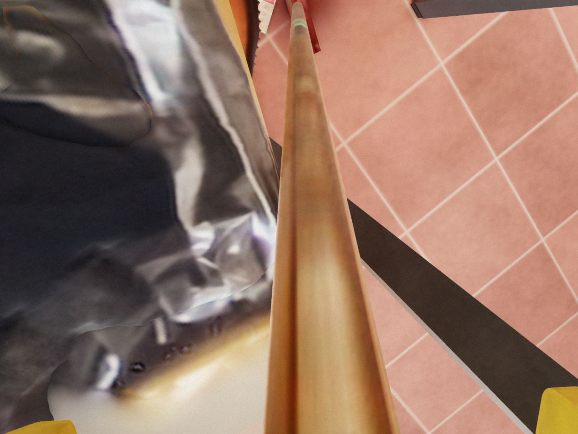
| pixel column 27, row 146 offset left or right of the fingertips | Left: 91 mm. |
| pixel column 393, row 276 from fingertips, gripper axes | Right: 103 mm, down: 195 mm, forward: 365 mm. |
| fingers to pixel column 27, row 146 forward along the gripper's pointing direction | 111 mm. |
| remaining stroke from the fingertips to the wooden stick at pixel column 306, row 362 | 6 mm. |
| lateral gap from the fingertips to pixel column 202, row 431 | Left: 39 mm. |
